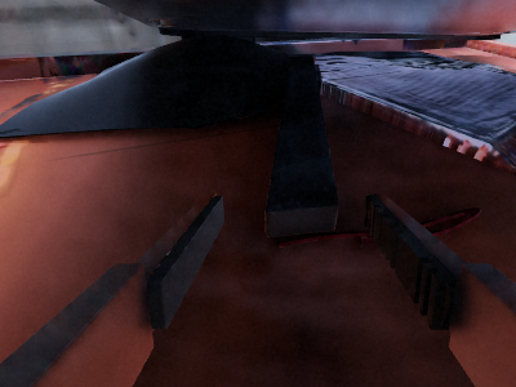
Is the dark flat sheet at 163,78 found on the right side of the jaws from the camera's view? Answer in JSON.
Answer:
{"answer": false}
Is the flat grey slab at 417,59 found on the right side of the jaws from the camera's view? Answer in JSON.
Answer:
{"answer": true}
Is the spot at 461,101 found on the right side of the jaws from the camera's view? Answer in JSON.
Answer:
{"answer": true}
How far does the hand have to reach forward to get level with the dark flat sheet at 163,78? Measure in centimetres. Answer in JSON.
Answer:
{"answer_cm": 12.8}
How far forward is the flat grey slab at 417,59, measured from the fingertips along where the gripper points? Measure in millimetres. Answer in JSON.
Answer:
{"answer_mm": 236}
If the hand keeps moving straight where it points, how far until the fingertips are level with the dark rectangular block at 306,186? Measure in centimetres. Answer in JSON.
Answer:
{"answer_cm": 1.3}
